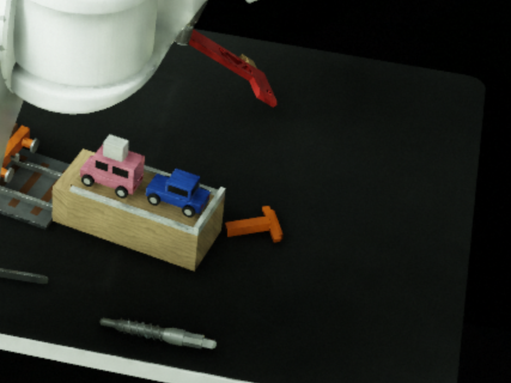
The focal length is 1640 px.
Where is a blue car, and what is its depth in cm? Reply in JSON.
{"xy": [183, 194], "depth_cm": 179.8}
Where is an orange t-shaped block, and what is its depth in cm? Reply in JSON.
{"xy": [254, 225], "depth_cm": 186.3}
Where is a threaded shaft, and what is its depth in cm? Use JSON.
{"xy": [127, 324], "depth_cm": 173.2}
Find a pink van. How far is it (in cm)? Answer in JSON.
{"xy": [117, 165], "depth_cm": 180.7}
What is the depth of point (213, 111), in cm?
204.4
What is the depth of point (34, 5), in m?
1.170
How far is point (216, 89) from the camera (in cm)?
208.0
